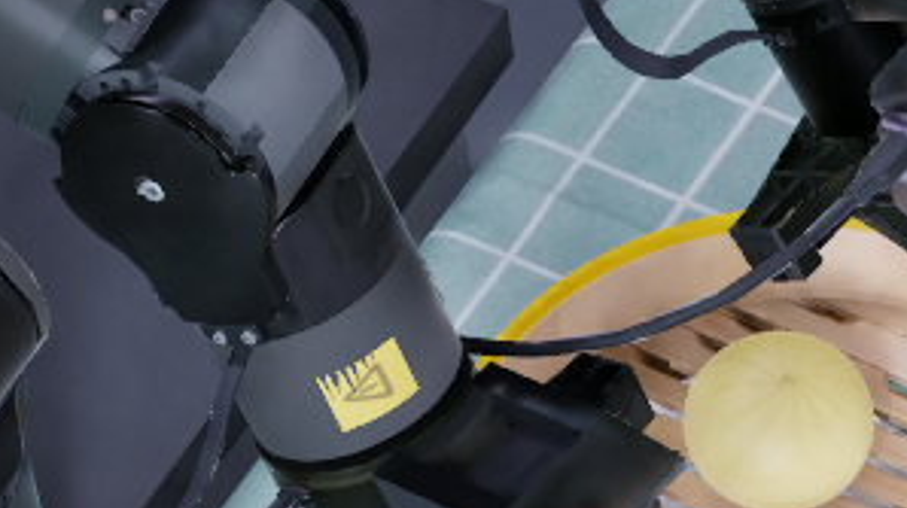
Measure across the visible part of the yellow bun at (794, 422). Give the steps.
True size ≈ 5.4 cm
Opposite edges: (685, 422), (873, 422)
Apparent size = 873 - 685 = 188 px
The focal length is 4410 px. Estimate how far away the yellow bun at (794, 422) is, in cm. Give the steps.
Depth = focal length × true size / apparent size = 4410 × 5.4 / 188 = 126.7 cm
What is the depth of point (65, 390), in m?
1.389
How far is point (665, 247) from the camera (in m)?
1.301
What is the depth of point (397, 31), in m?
1.487
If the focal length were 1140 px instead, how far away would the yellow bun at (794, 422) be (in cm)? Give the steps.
Depth = focal length × true size / apparent size = 1140 × 5.4 / 188 = 32.7 cm
